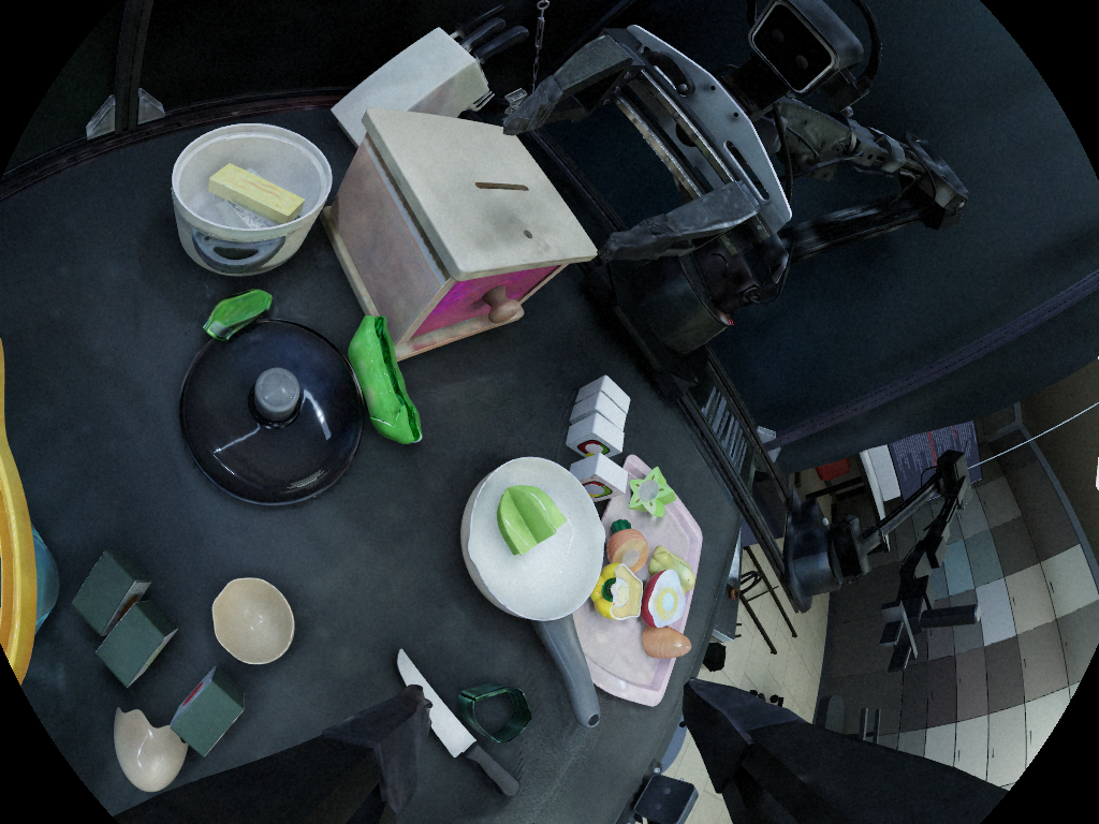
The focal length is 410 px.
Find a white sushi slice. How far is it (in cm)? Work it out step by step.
Pixel: (588, 405)
Edges: (574, 406), (624, 413)
Size in the image = √((624 − 574)² + (413 − 406)²) = 50 px
Real size ≈ 4.7 cm
Distance = focal length × real size / size in the image = 410 × 4.7 / 50 = 38.5 cm
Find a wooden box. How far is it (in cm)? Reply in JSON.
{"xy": [399, 238], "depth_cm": 23.1}
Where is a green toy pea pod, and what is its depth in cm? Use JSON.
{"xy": [374, 378], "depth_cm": 24.0}
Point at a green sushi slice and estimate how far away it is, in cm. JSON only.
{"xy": [213, 702], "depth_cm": 10.4}
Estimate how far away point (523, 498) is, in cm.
26.9
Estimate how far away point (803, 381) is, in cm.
61.7
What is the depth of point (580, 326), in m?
0.448
